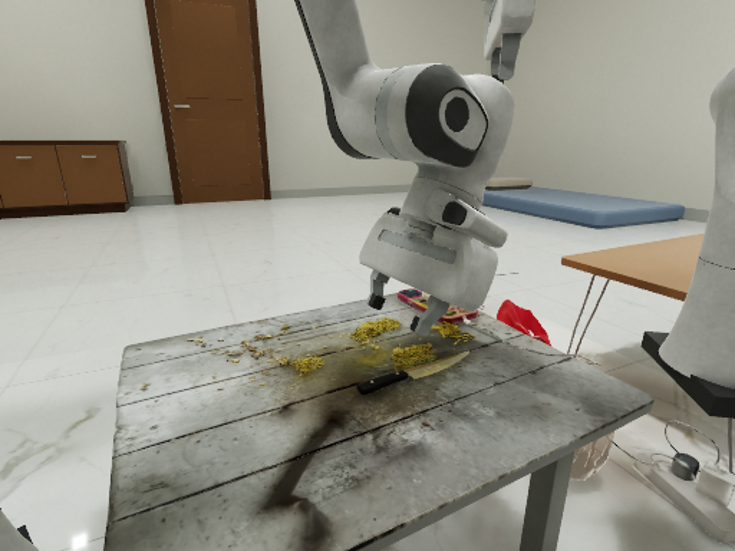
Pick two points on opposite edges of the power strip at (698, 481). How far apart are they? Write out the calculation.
Actual span ≈ 9.4 cm
Opposite edges: (677, 505), (714, 465)
Apparent span = √((714 − 677)² + (505 − 465)²) = 54 px
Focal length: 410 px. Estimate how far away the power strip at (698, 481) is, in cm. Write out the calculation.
Distance from the camera = focal length × actual span / apparent span = 410 × 9.4 / 54 = 71.4 cm
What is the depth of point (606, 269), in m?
0.879
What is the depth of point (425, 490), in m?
0.363
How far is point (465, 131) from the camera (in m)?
0.404
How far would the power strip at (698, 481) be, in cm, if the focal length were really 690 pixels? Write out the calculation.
Distance from the camera = focal length × actual span / apparent span = 690 × 9.4 / 54 = 120.1 cm
